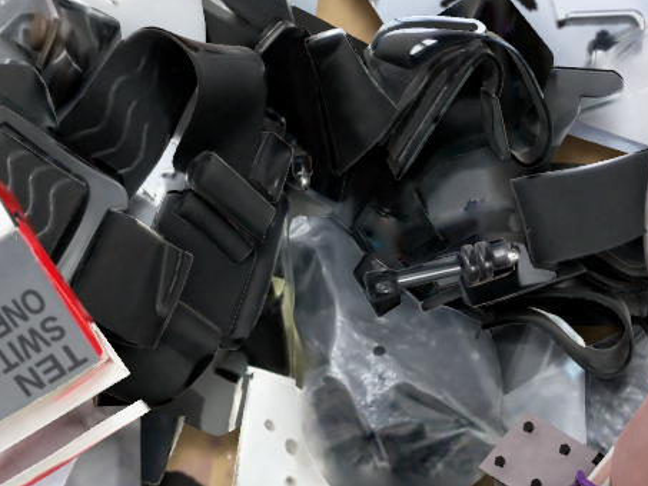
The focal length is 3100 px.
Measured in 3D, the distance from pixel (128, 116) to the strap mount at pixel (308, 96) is 8.7 cm.
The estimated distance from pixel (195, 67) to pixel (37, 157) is 7.1 cm.
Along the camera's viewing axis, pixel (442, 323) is 120.1 cm out.
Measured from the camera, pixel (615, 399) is 121.7 cm away.
